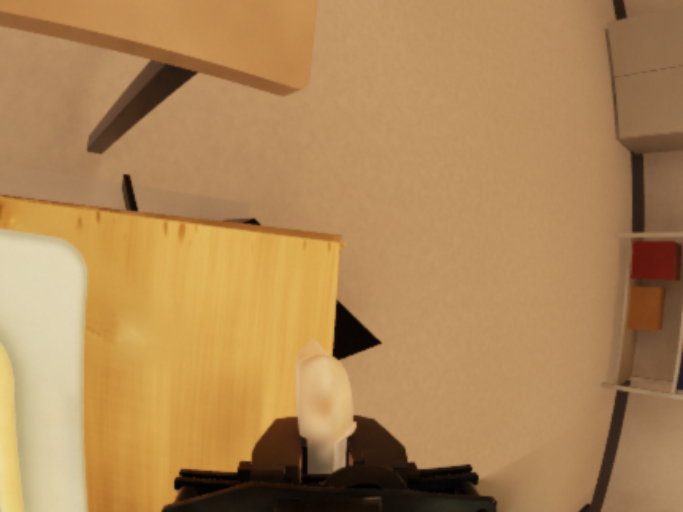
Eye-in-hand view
Operator: What's the distance to the spot at (151, 80) from the camera position?
Robot: 44.9 cm.
Operator: Estimate depth: the spot at (68, 468).
Robot: 11.9 cm.
Operator: How do the spot at (309, 457) and the spot at (30, 393) compare, which is closer to the camera?
Robot: The spot at (30, 393).
Operator: Which is farther away in this picture, the spot at (305, 468) or the spot at (45, 240)?
Robot: The spot at (305, 468).
Operator: Looking at this photo, what's the depth of the spot at (37, 362)?
Robot: 11.4 cm.
